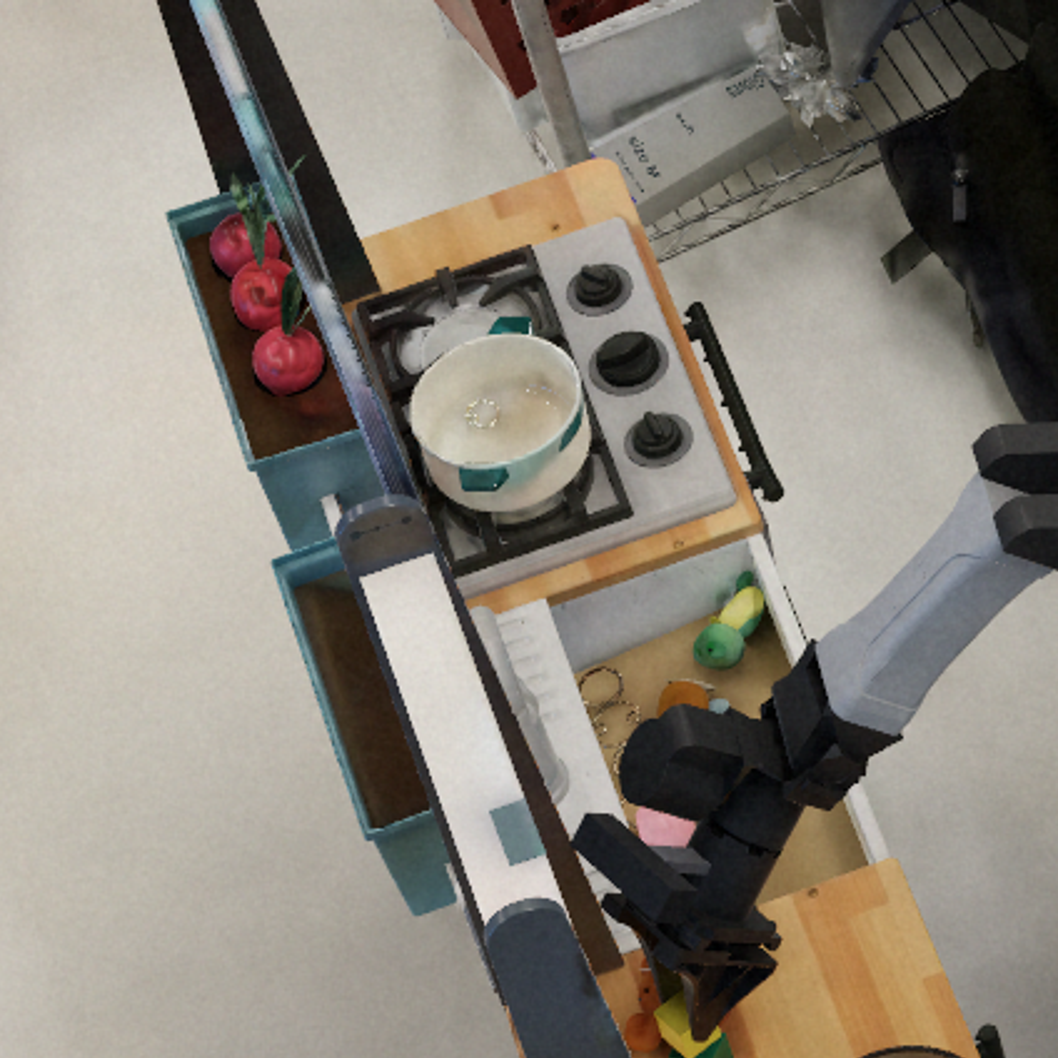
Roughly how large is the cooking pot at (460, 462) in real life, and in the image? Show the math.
Real span ≈ 12.6 cm
Edge pixels: (429, 469), (578, 372)
Span in the image = √((578 - 429)² + (469 - 372)²) = 178 px
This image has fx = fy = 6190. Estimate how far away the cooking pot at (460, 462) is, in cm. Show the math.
Distance = focal length · real span / span in the image = 6190 · 12.6 / 178 = 438.2 cm
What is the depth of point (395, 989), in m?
4.92
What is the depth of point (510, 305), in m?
4.55
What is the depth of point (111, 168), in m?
5.53
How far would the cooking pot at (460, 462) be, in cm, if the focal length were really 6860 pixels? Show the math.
Distance = focal length · real span / span in the image = 6860 · 12.6 / 178 = 485.6 cm
